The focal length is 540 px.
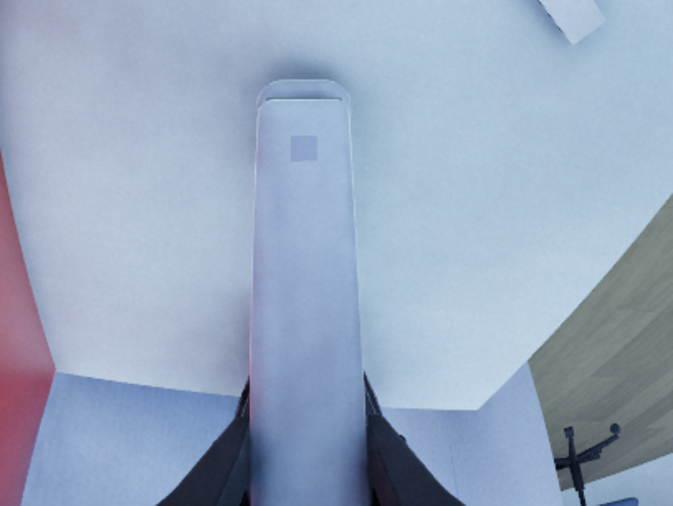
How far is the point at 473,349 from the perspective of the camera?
0.898 ft

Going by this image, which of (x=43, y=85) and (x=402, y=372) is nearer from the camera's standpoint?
(x=43, y=85)

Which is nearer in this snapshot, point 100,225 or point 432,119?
point 432,119

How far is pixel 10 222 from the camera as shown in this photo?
0.183m

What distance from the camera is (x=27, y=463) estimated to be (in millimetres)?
230

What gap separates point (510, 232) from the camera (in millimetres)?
207

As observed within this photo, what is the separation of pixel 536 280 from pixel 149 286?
17.0cm

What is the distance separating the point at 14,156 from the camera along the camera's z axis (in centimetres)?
16.5

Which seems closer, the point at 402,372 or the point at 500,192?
the point at 500,192

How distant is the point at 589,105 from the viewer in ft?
0.530

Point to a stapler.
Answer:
(293, 486)

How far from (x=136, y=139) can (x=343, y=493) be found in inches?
4.98

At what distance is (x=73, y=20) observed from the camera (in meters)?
0.131

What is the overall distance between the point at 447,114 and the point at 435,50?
0.024m

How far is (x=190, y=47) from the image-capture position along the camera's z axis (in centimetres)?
14.2

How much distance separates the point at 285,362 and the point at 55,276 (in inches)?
6.29

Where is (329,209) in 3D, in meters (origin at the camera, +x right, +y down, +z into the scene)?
(-0.001, -0.009, 0.116)

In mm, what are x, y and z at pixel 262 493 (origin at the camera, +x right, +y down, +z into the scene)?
(-14, 44, 93)
